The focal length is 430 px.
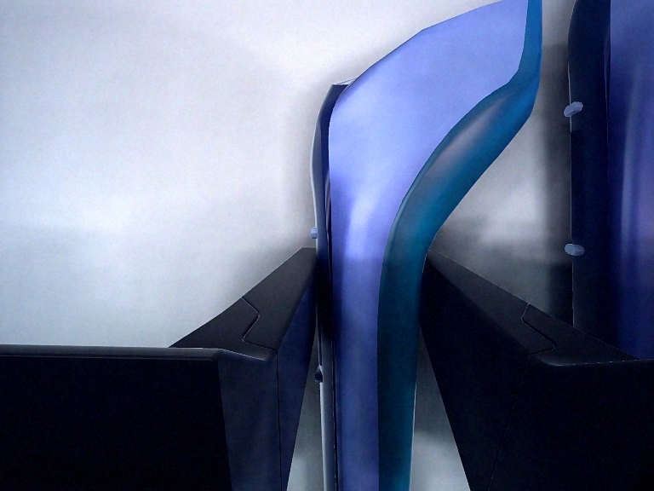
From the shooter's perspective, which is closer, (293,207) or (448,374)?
(448,374)

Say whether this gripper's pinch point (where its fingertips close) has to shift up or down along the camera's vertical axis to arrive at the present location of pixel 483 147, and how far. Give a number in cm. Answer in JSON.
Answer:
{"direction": "up", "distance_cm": 2.5}

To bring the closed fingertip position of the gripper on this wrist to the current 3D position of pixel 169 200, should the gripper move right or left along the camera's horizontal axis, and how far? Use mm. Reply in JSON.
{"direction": "left", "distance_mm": 52}

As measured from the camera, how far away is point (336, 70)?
0.384 feet

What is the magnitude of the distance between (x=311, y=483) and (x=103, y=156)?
0.359 ft

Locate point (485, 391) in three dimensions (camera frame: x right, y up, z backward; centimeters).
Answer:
(2.7, -2.5, -7.3)

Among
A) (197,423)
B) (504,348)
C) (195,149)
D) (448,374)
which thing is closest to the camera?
(197,423)

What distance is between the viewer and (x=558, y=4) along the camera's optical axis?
115 mm

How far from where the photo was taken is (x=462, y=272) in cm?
9.2

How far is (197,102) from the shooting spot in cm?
11.9

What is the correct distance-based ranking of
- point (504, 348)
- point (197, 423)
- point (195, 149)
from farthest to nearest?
point (195, 149) > point (504, 348) > point (197, 423)

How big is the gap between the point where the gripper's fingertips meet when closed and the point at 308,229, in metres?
0.02

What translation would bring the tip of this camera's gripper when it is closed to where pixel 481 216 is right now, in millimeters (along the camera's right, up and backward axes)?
(34, 14, -7)

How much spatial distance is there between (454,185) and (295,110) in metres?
0.05

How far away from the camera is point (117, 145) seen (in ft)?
0.39

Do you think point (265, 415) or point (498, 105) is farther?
point (498, 105)

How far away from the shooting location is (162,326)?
12.2cm

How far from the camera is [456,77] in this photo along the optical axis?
3.21 inches

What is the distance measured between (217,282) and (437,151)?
0.07m

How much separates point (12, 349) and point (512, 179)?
11.5 cm

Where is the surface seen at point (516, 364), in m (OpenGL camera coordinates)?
(0.028, -0.017, -0.063)

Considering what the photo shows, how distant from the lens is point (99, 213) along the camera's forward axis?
4.76 inches

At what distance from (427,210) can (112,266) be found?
0.09 meters

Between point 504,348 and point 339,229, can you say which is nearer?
point 504,348

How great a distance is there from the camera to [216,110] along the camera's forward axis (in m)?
0.12

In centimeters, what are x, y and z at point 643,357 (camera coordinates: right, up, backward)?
(7.2, -2.5, -9.8)
